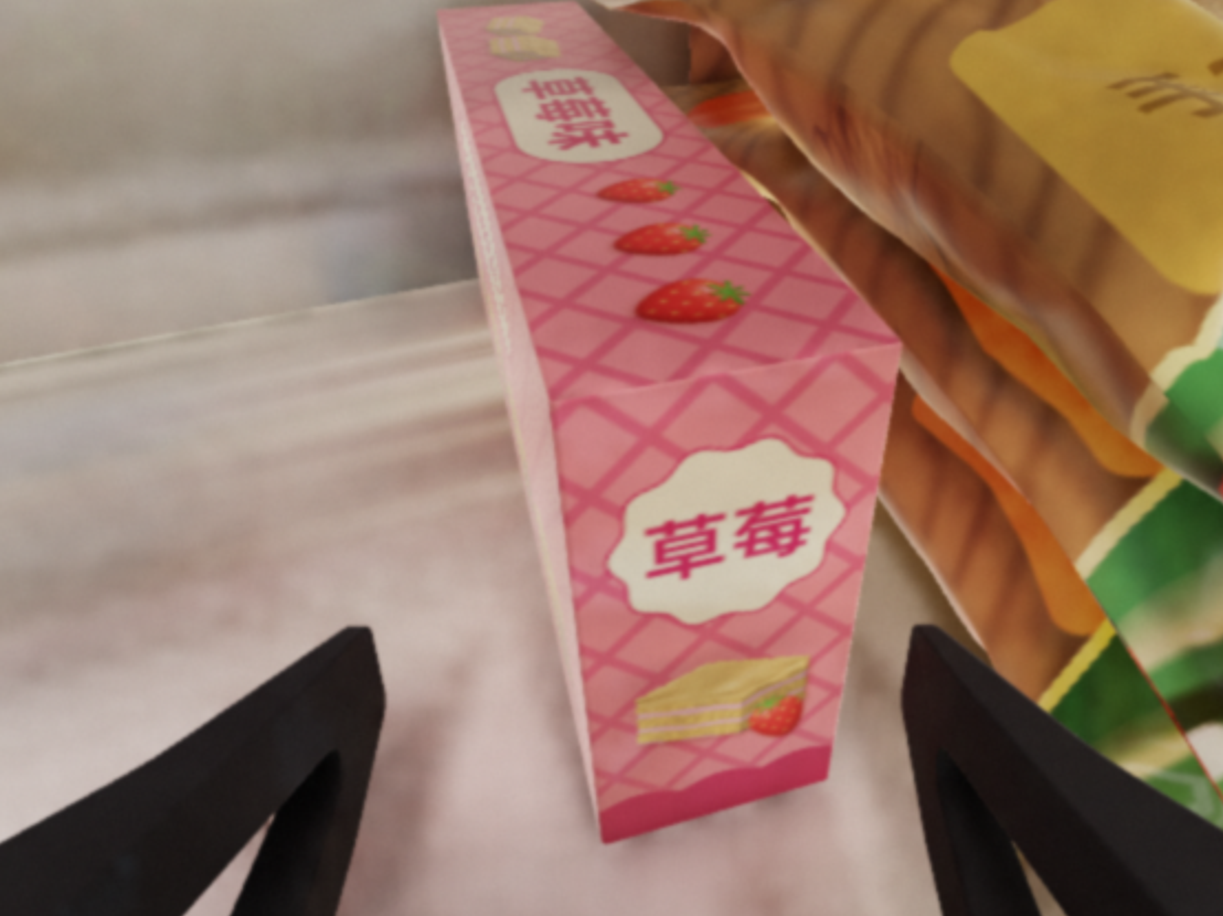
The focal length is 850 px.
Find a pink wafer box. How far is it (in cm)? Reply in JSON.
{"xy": [720, 435], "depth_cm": 9.4}
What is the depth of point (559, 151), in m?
0.144
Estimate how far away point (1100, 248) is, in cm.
9.5
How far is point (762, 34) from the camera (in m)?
0.153
